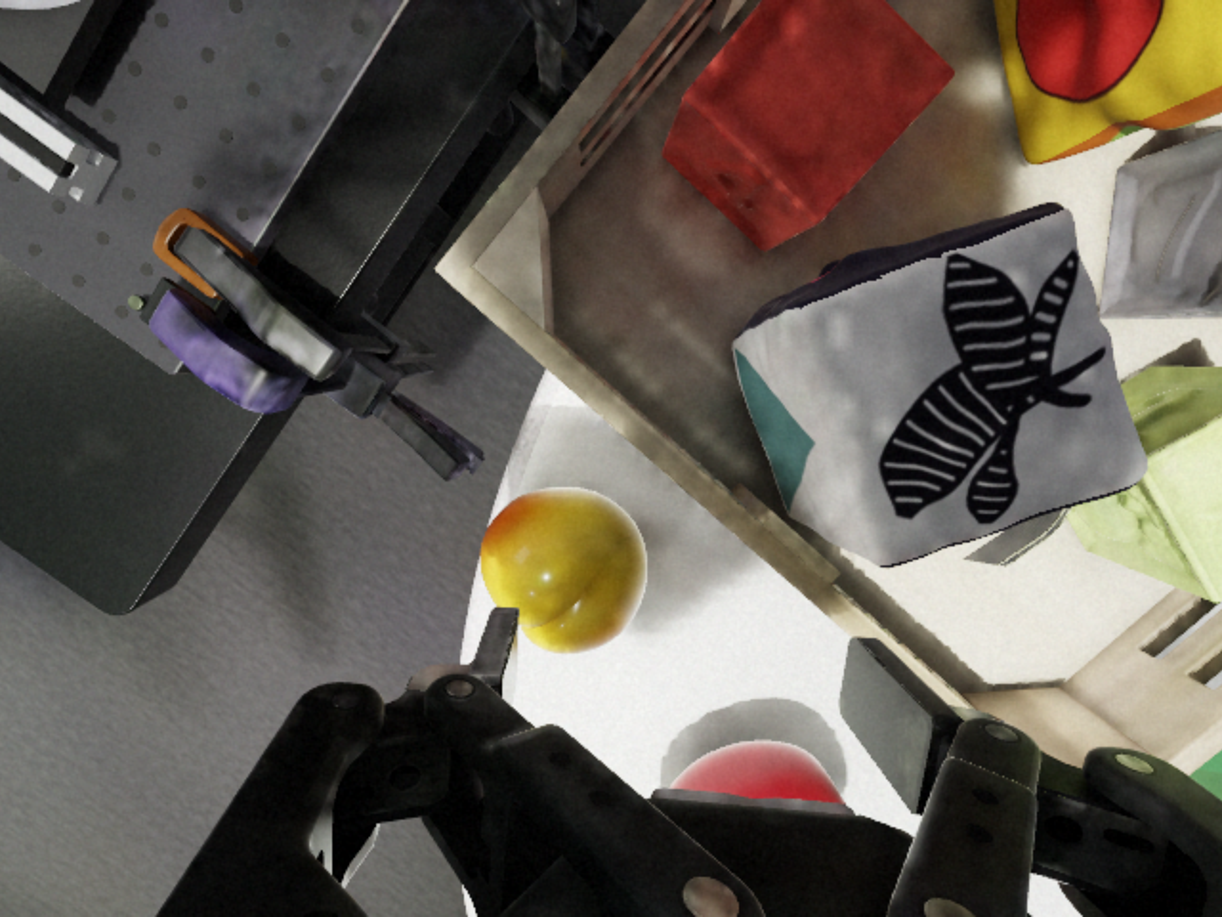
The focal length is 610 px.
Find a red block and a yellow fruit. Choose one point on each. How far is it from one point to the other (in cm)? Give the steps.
Red block: at (810, 79), depth ≈ 17.5 cm
Yellow fruit: at (529, 551), depth ≈ 20.1 cm
Difference in the image plane ≈ 16.0 cm
Depth difference = 20.1 − 17.5 = 2.6 cm
Distance = √(difference in the image plane² + depth difference²) = √(16.0² + 2.6²) = 16.2 cm
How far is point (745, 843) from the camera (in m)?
0.082
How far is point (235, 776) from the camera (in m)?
1.507
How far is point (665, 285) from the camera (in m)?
0.236
